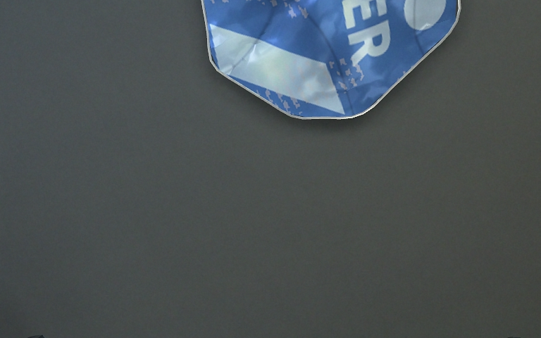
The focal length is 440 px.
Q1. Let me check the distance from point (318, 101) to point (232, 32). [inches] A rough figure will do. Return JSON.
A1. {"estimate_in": 2}

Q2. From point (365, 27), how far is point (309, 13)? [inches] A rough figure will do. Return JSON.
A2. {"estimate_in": 1}

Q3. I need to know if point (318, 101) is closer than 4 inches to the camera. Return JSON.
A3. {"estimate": false}

